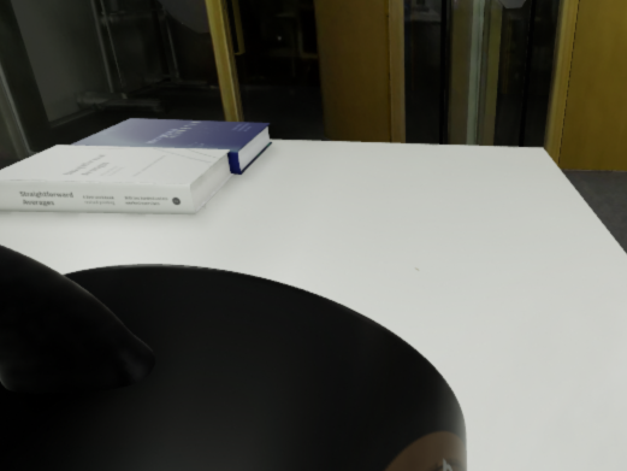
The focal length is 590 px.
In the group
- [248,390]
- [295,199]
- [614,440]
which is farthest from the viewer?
[295,199]

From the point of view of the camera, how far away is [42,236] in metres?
0.740

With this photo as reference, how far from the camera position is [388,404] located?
0.079 metres

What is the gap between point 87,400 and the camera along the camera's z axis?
71 millimetres

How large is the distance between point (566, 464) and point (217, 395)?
31.1 cm

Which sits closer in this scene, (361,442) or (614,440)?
(361,442)

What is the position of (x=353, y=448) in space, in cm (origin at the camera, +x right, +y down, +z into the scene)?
(0.5, 2.7, 7.1)

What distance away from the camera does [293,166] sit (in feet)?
3.272

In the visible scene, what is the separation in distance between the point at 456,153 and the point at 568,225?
0.389 metres

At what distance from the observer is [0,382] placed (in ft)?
0.256

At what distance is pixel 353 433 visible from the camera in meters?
0.073

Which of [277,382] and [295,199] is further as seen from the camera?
[295,199]

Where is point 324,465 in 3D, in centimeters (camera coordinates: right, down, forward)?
(0.1, 2.7, 6.8)

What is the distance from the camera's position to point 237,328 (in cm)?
7.9

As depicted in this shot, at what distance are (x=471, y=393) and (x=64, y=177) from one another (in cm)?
59.9

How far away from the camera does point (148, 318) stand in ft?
0.263

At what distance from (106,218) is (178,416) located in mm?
753
